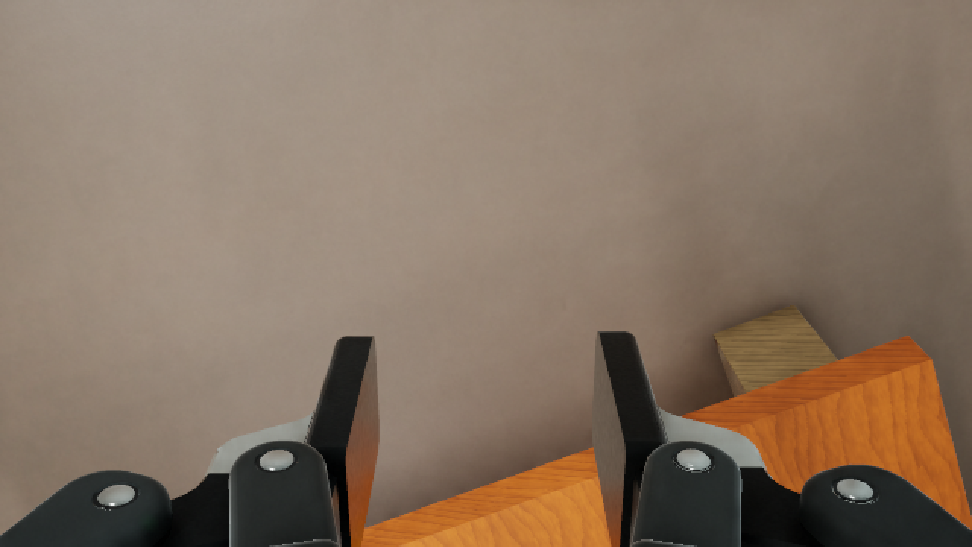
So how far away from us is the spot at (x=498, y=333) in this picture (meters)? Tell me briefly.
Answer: Somewhere near 0.469 m.
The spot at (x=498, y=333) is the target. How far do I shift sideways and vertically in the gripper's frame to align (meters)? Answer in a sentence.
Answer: Move the gripper 0.006 m right and 0.125 m down.
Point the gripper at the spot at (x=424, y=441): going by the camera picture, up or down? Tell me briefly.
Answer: Down, in the camera frame.
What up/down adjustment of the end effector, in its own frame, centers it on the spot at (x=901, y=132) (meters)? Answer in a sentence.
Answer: Go 0.031 m down.
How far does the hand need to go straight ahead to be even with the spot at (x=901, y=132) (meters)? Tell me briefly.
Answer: 0.277 m from the fingertips.
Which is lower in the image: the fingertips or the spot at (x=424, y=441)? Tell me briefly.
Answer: The spot at (x=424, y=441) is lower in the image.
